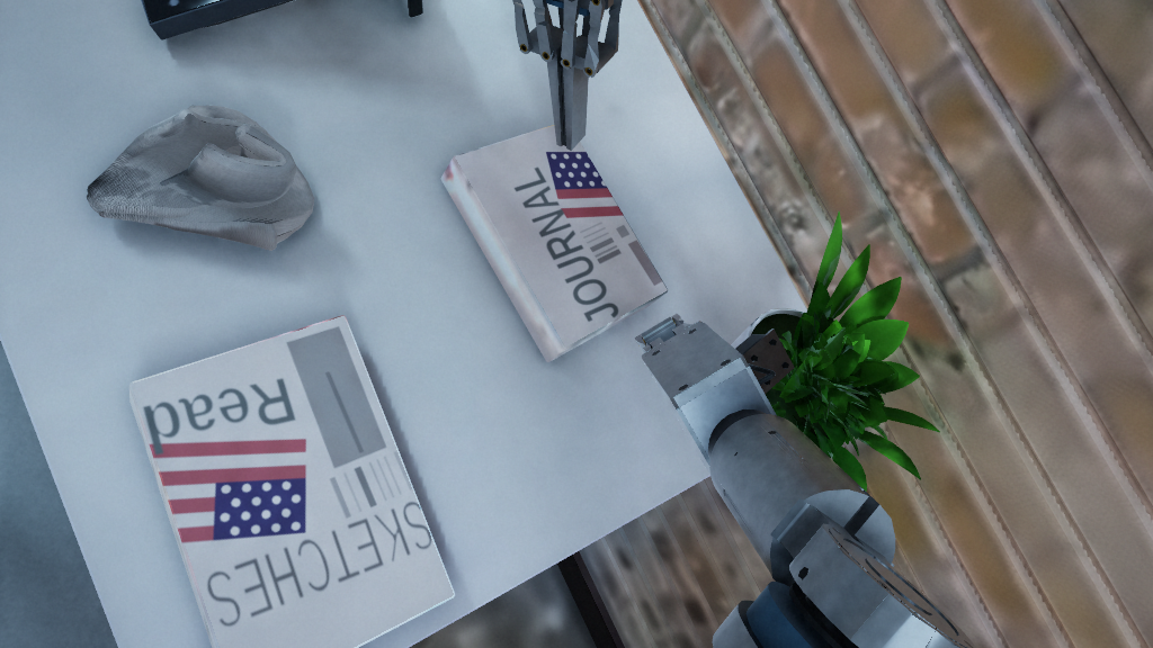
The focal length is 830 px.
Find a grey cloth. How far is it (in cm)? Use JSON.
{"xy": [219, 169], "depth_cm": 51.2}
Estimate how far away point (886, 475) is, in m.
0.785
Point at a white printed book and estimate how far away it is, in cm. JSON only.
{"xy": [556, 245], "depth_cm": 64.6}
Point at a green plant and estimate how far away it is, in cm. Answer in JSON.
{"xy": [824, 399], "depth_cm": 57.2}
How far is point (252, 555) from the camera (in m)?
0.475
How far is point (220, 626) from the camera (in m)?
0.456
